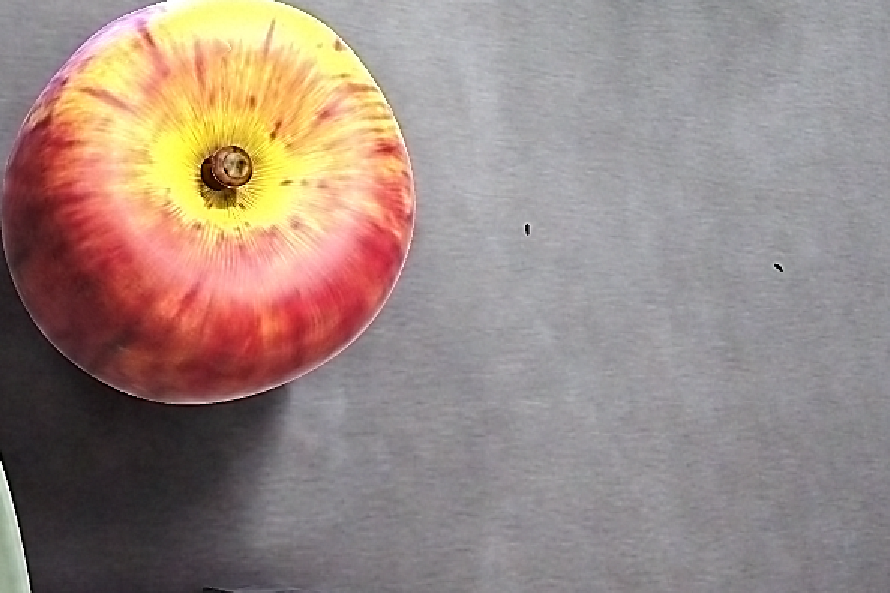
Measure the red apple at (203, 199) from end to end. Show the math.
Actual size ~ 6.9 cm
Edges: (10, 272), (399, 126)
Size in the image = sqrt((399 - 10)**2 + (272 - 126)**2) = 415 px
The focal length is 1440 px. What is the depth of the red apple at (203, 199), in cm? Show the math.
Depth = focal length * actual size / size in the image = 1440 * 6.9 / 415 = 23.9 cm
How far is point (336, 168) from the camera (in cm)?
23.7
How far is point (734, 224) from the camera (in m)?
0.350
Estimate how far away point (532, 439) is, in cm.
31.4
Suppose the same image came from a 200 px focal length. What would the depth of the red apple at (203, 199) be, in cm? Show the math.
Depth = focal length * actual size / size in the image = 200 * 6.9 / 415 = 3.3 cm
